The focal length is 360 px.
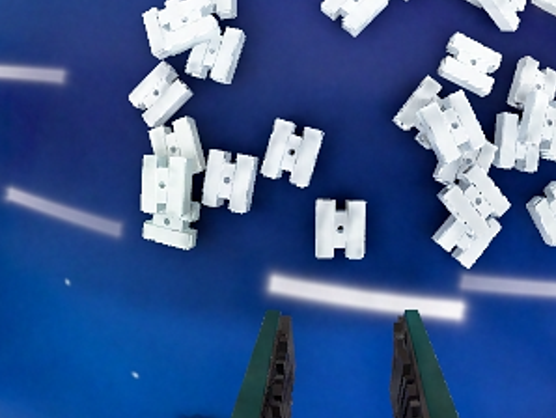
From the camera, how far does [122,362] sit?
6.19 inches

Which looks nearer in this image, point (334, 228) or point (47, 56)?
point (334, 228)

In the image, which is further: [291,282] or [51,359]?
[51,359]

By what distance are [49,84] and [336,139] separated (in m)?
0.14

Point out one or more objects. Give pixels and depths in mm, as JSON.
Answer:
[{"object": "white h-shaped block", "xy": [355, 215], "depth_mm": 125}]

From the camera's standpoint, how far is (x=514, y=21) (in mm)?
106

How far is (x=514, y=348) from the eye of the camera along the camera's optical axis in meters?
0.13

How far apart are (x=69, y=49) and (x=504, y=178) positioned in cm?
20.3

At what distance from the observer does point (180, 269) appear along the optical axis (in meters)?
0.15

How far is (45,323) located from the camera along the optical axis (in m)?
0.16

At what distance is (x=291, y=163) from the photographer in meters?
0.13

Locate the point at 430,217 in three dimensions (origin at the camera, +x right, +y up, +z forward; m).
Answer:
(0.057, -0.004, 0.128)

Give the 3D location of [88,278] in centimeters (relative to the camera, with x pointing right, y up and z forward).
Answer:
(-9.0, -3.4, 15.4)

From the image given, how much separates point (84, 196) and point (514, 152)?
0.589 feet

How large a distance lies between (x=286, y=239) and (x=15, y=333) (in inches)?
6.89

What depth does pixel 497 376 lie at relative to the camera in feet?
0.43

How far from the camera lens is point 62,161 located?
151 millimetres

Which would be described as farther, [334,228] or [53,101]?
[53,101]
